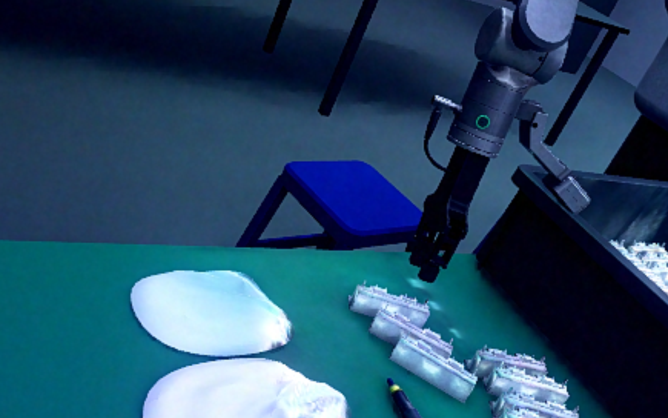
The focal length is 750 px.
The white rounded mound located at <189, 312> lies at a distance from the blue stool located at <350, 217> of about 0.97 m.
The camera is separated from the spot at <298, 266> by 0.87 m.
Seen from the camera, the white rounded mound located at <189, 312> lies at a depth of 0.71 m.
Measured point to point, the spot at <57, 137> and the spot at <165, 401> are 1.91 m apart.
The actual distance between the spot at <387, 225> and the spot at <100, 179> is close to 0.99 m.
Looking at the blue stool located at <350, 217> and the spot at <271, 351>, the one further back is the blue stool located at <350, 217>.
